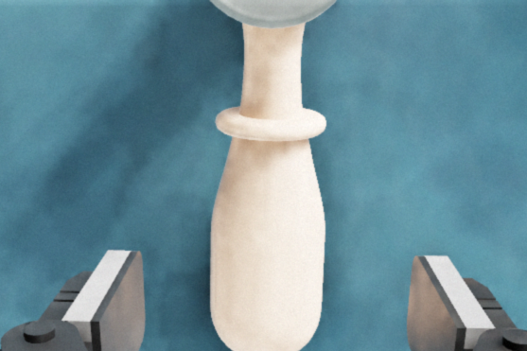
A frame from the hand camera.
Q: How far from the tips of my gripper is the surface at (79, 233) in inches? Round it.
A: 3 inches
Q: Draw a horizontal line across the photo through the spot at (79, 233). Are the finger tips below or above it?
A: below
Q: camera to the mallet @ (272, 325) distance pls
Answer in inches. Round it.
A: 7 inches
